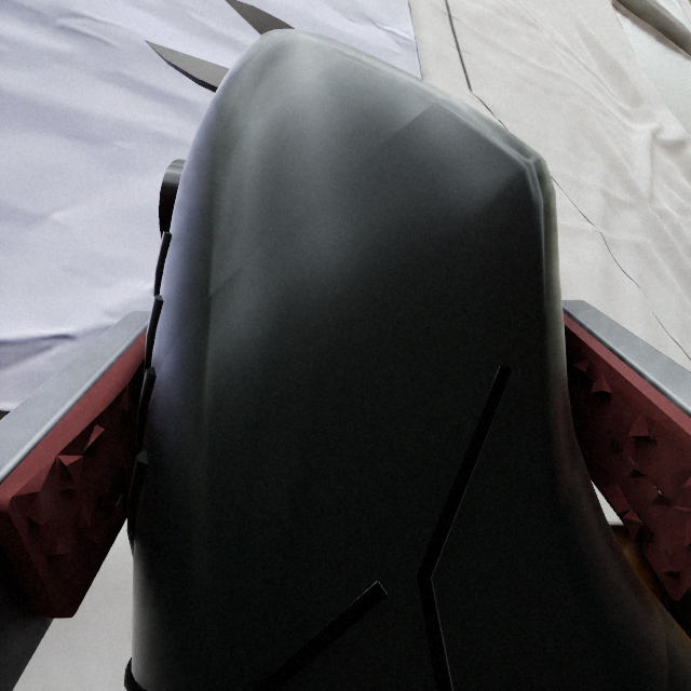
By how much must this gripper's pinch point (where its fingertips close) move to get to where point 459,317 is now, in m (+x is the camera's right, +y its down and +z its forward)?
(0.010, -0.004, -0.030)

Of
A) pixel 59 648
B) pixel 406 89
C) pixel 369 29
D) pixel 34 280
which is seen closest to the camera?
pixel 406 89

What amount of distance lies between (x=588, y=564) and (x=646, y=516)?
0.015 m

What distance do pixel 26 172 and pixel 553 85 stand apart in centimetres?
44.5

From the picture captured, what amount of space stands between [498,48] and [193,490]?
0.471 metres

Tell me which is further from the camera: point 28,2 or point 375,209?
point 28,2

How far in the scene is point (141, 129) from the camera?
6.94 inches

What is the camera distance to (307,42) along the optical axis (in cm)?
6.4

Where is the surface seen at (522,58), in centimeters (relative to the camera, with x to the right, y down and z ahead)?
(16.5, -26.9, 39.3)

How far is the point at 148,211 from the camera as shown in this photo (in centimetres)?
16.4

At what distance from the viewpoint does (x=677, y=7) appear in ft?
2.248

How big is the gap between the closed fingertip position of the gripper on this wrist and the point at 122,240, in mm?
124

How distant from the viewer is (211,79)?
83 millimetres

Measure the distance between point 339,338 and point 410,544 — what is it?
0.020 metres

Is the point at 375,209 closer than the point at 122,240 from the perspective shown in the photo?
Yes

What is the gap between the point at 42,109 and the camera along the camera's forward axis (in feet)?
0.526

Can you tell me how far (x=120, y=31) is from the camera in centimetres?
19.0

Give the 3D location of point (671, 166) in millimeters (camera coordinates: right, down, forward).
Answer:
(361, -198, 464)

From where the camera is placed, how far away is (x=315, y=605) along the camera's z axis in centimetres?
3.4

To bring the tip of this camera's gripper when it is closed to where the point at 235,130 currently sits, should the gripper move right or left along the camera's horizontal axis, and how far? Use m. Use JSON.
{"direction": "left", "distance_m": 0.017}

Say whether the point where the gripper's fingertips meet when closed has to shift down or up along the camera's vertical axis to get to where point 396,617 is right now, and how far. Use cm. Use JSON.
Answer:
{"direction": "down", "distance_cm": 2.0}

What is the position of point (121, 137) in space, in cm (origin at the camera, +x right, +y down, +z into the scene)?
(-9.1, -8.5, 17.1)

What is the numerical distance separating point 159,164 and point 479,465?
7.23 inches

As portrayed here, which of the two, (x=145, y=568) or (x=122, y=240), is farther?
(x=122, y=240)

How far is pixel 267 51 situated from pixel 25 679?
0.157 meters

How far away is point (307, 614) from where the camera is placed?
0.110 feet

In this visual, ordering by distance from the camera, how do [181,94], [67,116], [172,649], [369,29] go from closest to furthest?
[172,649] → [67,116] → [181,94] → [369,29]
